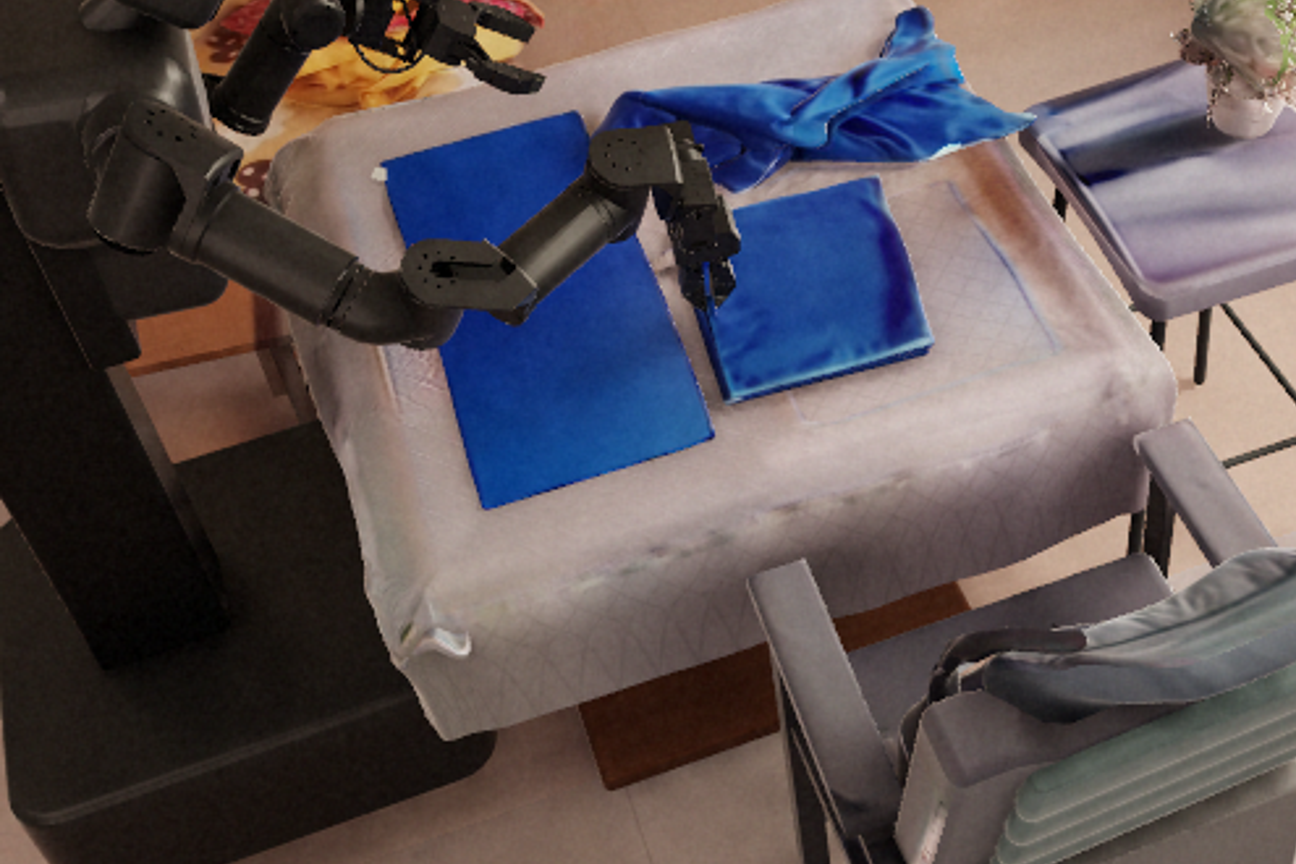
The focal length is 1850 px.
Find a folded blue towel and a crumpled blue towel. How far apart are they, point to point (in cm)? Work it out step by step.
Folded blue towel: at (823, 255), depth ~ 240.6 cm
Crumpled blue towel: at (765, 134), depth ~ 253.5 cm
Offset in the image plane ~ 19.0 cm
Depth offset = 253.5 - 240.6 = 12.9 cm
Total distance = sqrt(offset in the image plane**2 + depth offset**2) = sqrt(19.0**2 + 12.9**2) = 23.0 cm
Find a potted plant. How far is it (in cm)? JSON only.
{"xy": [1239, 32], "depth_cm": 241.0}
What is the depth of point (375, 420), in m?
2.269
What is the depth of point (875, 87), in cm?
256.9
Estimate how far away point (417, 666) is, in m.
2.090
